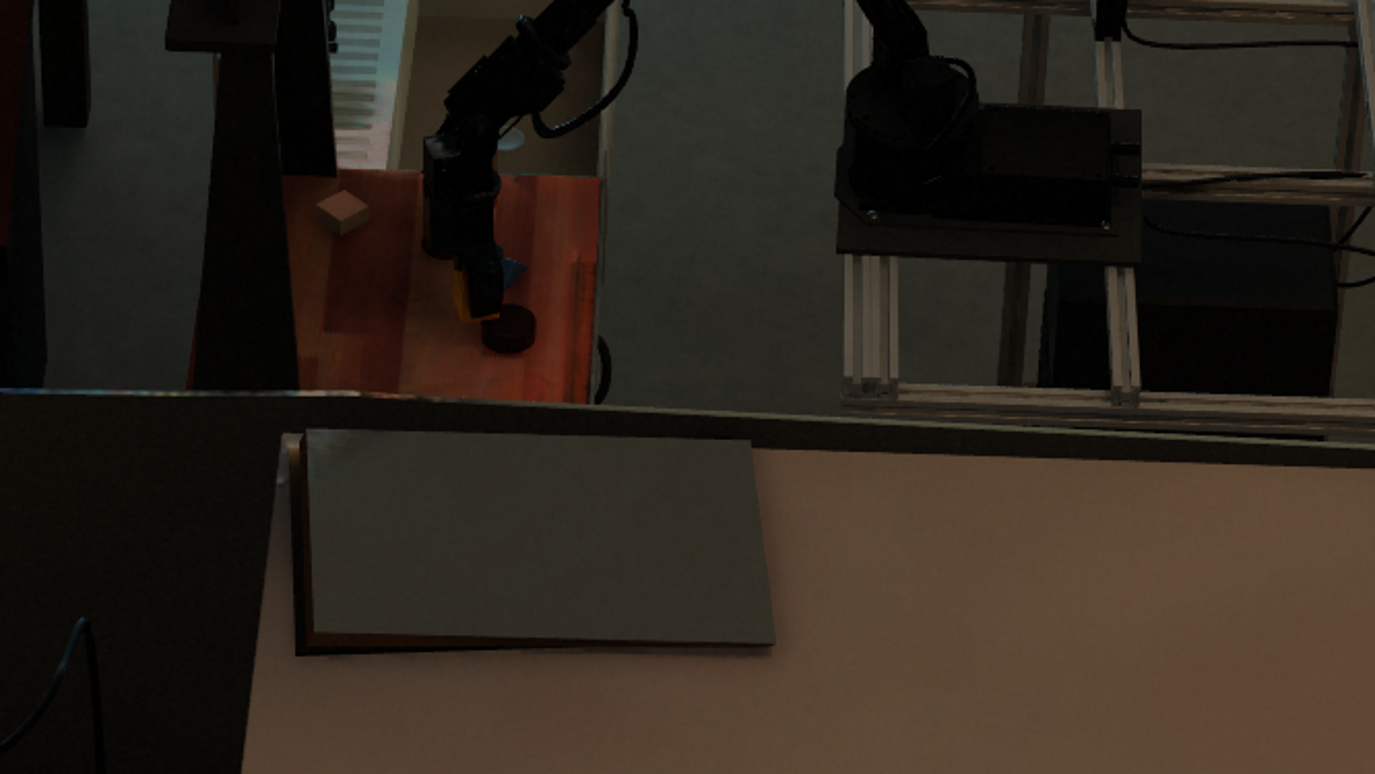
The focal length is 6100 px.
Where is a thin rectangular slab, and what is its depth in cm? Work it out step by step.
Pixel: (643, 521)
Edges: (291, 543), (761, 534)
Size in the image = √((761 − 291)² + (543 − 534)²) = 470 px
Actual size ≈ 31.1 cm
Depth = focal length × actual size / size in the image = 6100 × 31.1 / 470 = 403.6 cm
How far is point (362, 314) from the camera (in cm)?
451.2
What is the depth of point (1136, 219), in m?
4.550
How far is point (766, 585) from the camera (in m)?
4.021
